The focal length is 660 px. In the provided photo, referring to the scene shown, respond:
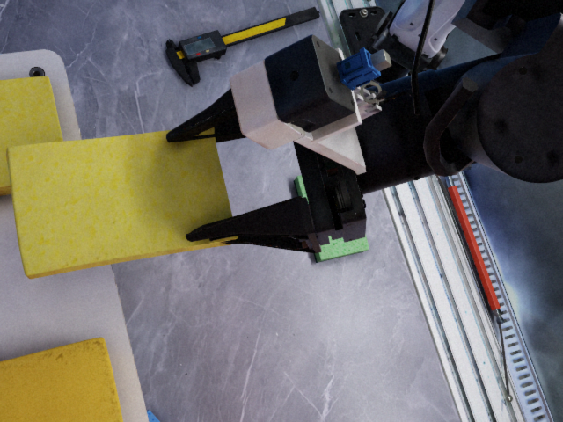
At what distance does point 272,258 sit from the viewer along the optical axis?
842 millimetres

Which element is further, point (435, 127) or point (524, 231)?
point (524, 231)

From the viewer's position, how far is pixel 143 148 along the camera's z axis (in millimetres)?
393

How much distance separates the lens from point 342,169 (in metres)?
0.35

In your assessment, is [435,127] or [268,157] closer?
[435,127]

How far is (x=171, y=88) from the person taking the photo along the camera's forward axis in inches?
34.50

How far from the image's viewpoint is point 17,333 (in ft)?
1.36

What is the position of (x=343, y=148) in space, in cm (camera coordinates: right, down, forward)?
(3.1, -3.2, 33.3)

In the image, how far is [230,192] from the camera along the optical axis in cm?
85.4

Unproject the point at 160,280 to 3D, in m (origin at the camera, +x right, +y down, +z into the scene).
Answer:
(-0.145, 0.084, 0.796)

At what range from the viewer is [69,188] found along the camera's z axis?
1.225 feet

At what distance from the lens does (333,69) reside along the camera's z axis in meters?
0.29

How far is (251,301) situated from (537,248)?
431mm

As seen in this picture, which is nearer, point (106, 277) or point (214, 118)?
point (214, 118)

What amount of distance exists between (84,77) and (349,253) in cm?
40.8

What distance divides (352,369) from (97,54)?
1.703 feet

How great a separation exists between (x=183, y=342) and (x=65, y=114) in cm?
38.8
